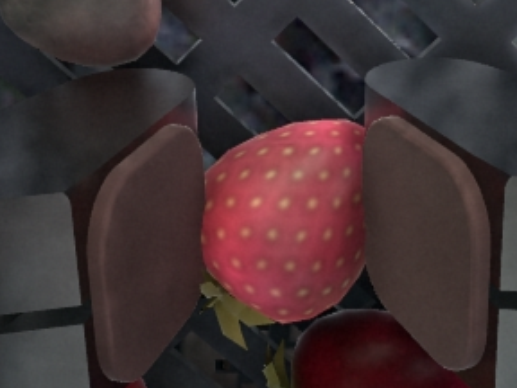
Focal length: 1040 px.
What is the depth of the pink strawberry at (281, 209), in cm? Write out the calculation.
Physical size ≈ 2.9 cm
Opposite edges: (281, 127), (281, 323)
Size in pixels = 323 - 127 = 196 px
Distance from the camera = focal length · physical size / size in pixels = 1040 · 2.9 / 196 = 15.4 cm
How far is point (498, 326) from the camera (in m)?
0.13
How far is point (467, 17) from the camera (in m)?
0.18
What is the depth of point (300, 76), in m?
0.18
